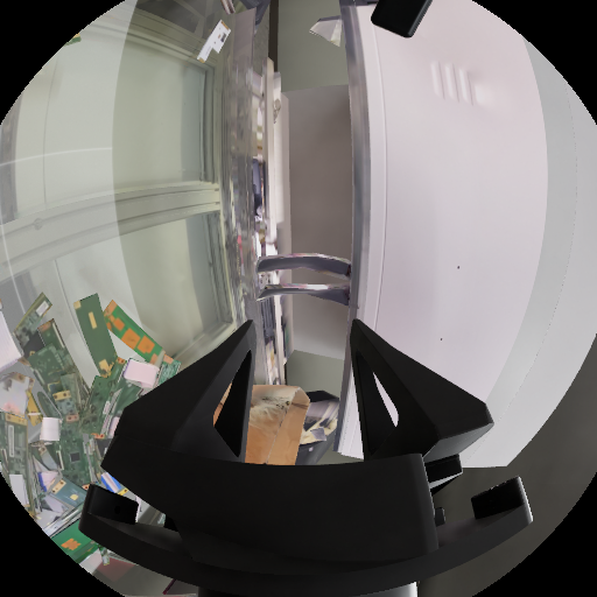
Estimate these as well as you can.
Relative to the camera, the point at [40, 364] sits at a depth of 13.9 centimeters.
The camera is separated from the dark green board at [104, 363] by 22.7 centimeters.
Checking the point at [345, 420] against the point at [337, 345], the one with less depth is the point at [345, 420].
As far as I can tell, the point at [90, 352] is 20.7 centimeters from the camera.
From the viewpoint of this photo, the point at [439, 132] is 26.6 centimeters away.
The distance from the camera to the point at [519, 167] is 22.8 centimeters.
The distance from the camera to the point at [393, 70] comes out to 24.1 centimeters.
